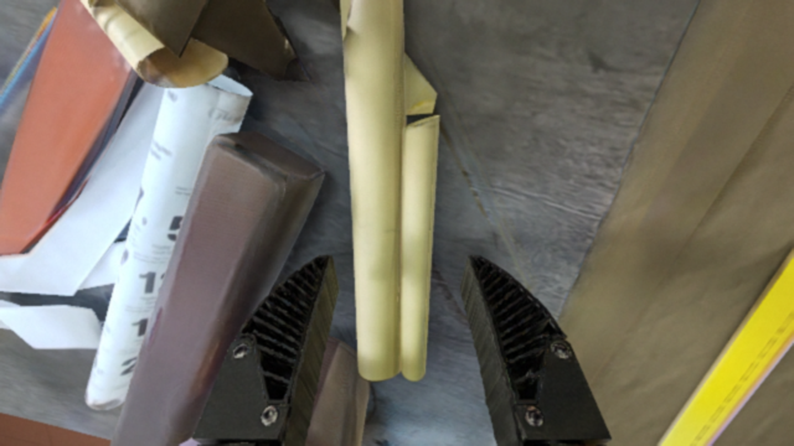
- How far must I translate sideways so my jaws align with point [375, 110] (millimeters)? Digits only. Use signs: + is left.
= 11
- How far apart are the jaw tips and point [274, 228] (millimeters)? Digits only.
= 64
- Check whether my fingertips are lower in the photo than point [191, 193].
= yes
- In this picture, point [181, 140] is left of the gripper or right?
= left
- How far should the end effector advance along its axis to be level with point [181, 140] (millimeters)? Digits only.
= 29
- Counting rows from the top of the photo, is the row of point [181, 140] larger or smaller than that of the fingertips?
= smaller
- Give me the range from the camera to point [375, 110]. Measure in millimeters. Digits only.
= 127
